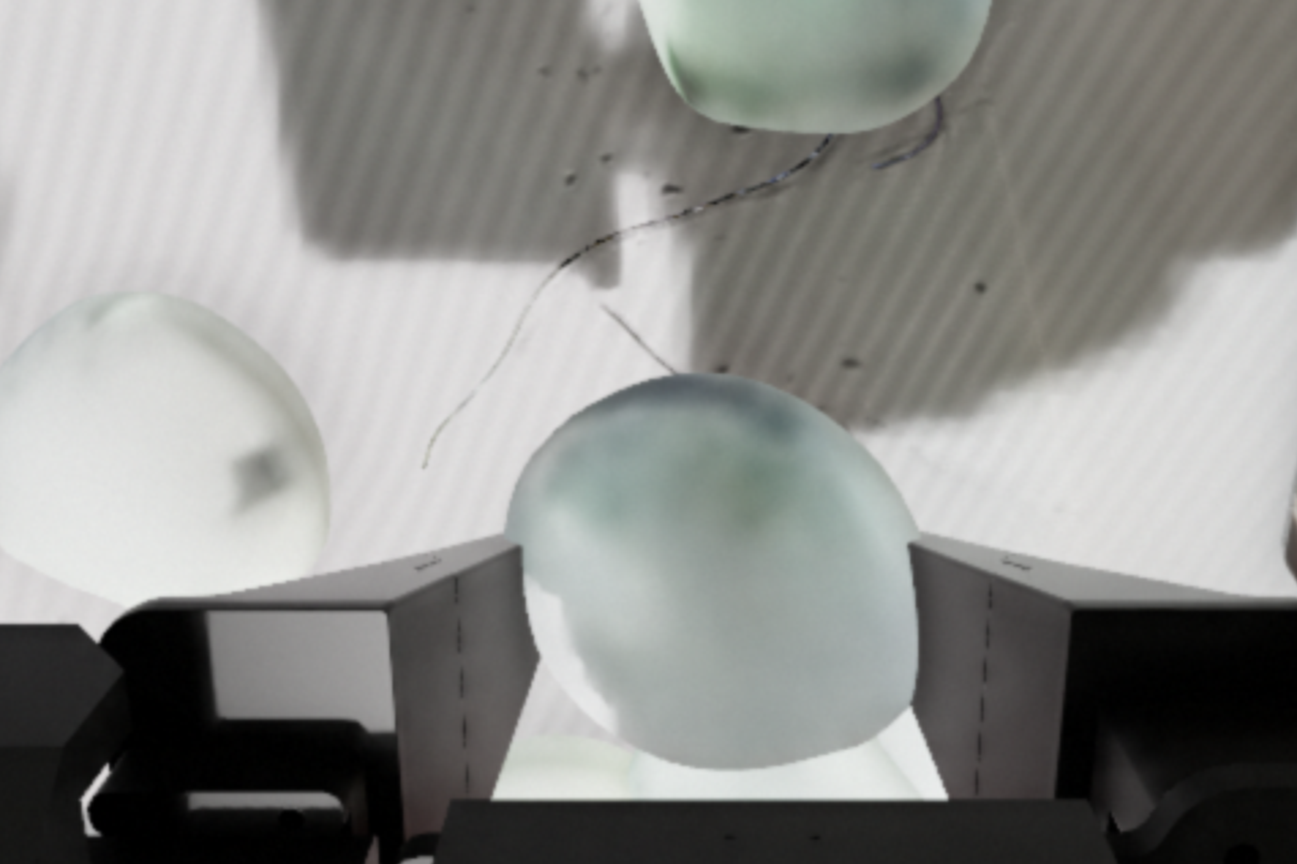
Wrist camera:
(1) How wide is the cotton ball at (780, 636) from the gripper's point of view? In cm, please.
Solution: 5.2
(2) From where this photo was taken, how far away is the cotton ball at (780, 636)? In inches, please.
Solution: 6.2
